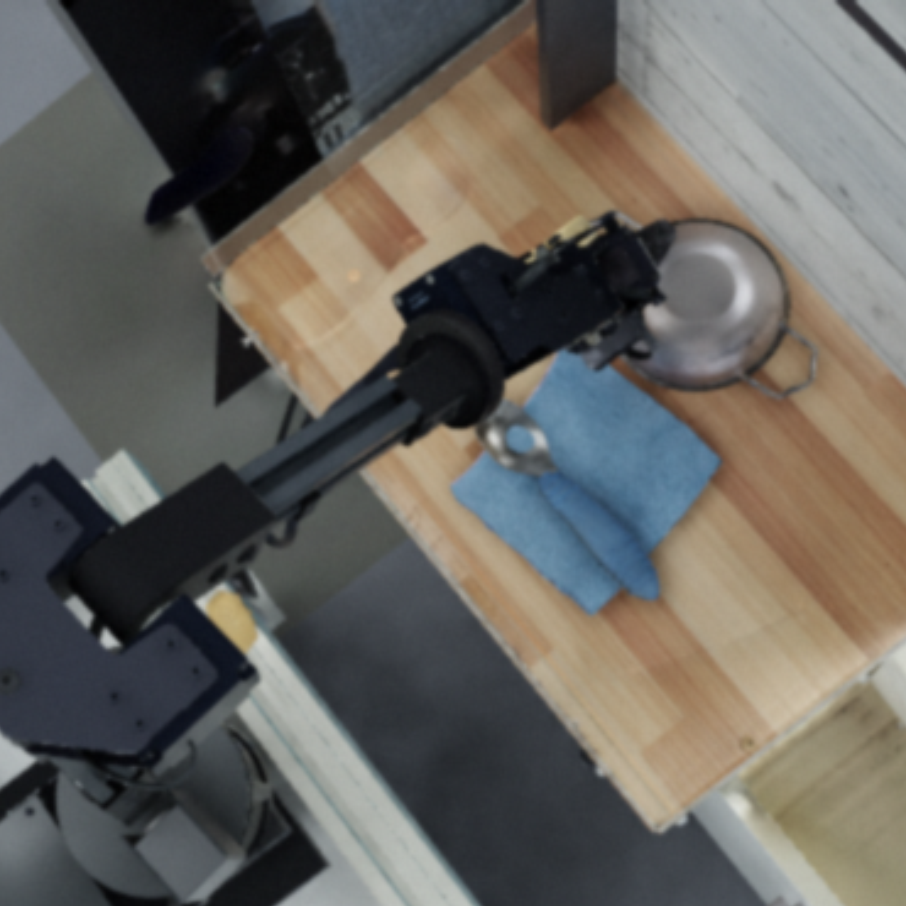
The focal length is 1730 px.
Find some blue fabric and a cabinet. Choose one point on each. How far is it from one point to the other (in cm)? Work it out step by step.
Blue fabric: pixel (574, 410), depth ≈ 92.2 cm
Cabinet: pixel (755, 838), depth ≈ 94.3 cm
Gap in the image plane ≈ 25.4 cm
Depth gap = 94.3 − 92.2 = 2.1 cm
Distance = √(gap in the image plane² + depth gap²) = √(25.4² + 2.1²) = 25.5 cm
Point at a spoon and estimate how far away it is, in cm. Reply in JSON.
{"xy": [620, 549], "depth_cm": 88.9}
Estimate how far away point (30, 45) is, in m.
1.63
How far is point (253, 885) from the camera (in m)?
0.92
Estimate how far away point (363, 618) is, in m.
1.45
